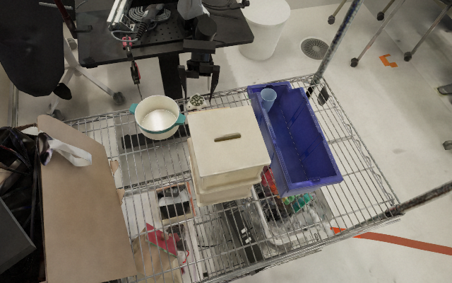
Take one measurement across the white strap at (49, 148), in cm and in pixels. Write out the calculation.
Real size ≈ 5.6 cm
Edge pixels: (42, 164), (55, 138)
Size in the image = √((55 - 42)² + (164 - 138)²) = 29 px
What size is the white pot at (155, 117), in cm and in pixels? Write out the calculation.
Real size ≈ 13.5 cm
Edge pixels: (147, 97), (170, 136)
Size in the image = √((170 - 147)² + (136 - 97)²) = 45 px
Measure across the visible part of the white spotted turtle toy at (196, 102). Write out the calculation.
Real size ≈ 6.4 cm
Edge pixels: (186, 108), (204, 98)
Size in the image = √((204 - 186)² + (108 - 98)²) = 21 px
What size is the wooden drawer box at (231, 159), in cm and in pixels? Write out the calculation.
Real size ≈ 18.2 cm
Edge pixels: (221, 109), (237, 187)
Size in the image = √((237 - 221)² + (187 - 109)²) = 80 px
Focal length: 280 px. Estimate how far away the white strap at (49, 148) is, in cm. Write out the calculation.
Depth = focal length × real size / size in the image = 280 × 5.6 / 29 = 54.1 cm
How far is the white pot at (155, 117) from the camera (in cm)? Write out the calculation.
Depth = focal length × real size / size in the image = 280 × 13.5 / 45 = 84.0 cm
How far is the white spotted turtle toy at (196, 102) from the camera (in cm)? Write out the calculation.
Depth = focal length × real size / size in the image = 280 × 6.4 / 21 = 85.3 cm
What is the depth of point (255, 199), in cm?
122.4
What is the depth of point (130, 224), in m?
1.105
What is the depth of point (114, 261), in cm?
59.7
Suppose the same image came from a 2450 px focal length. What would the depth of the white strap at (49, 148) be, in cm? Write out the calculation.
Depth = focal length × real size / size in the image = 2450 × 5.6 / 29 = 473.1 cm
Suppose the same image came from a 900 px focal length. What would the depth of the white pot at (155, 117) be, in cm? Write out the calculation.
Depth = focal length × real size / size in the image = 900 × 13.5 / 45 = 270.0 cm
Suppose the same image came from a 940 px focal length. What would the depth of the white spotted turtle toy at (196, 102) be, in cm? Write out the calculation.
Depth = focal length × real size / size in the image = 940 × 6.4 / 21 = 286.5 cm
